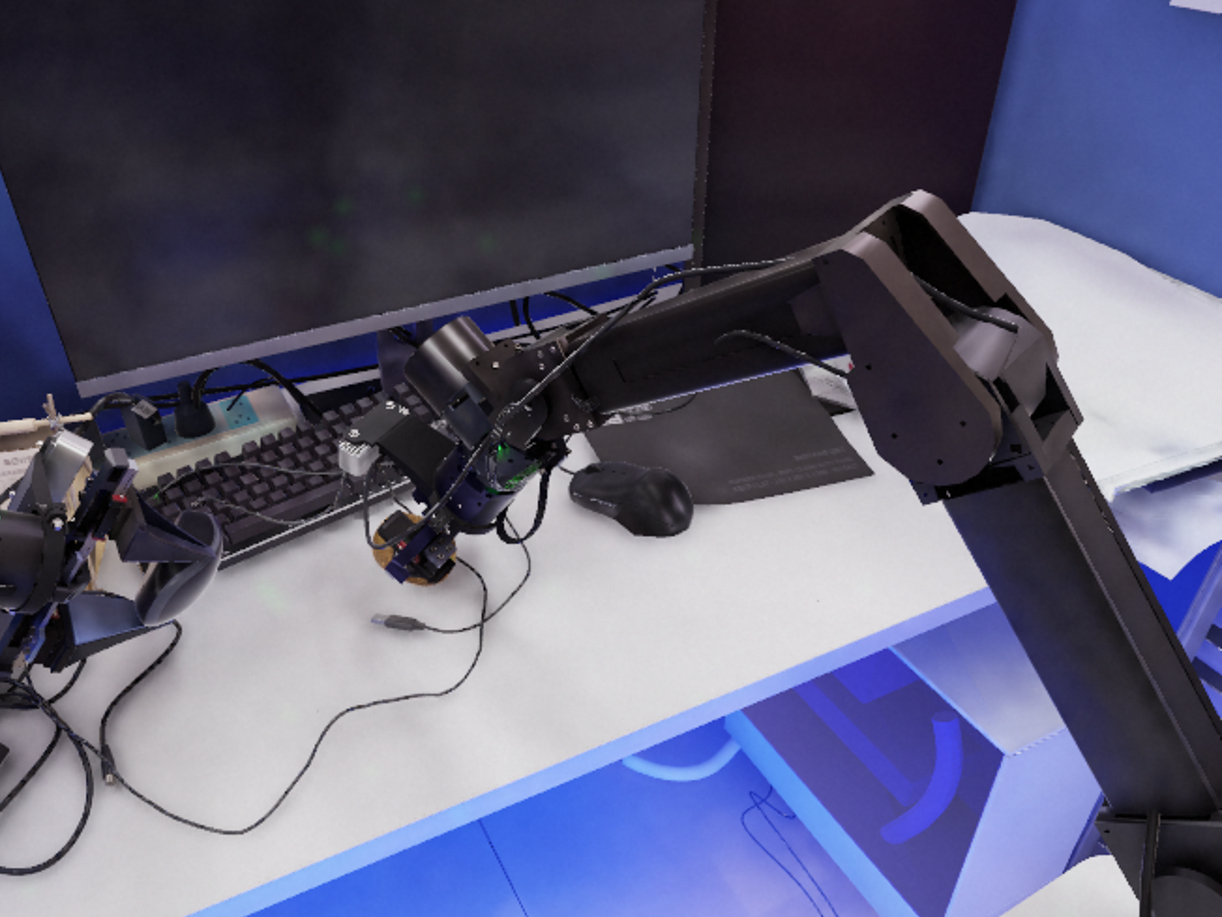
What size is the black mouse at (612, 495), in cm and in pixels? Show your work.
Physical span ≈ 11.5 cm
Edges: (567, 489), (693, 508)
Span in pixels = √((693 - 567)² + (508 - 489)²) = 127 px
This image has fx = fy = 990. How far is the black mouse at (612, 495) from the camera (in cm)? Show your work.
Depth = focal length × physical span / span in pixels = 990 × 11.5 / 127 = 89.6 cm
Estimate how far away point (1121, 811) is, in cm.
48.8
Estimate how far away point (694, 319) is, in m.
0.516
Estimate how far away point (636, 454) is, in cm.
96.1
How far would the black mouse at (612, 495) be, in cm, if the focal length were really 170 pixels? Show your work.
Depth = focal length × physical span / span in pixels = 170 × 11.5 / 127 = 15.4 cm
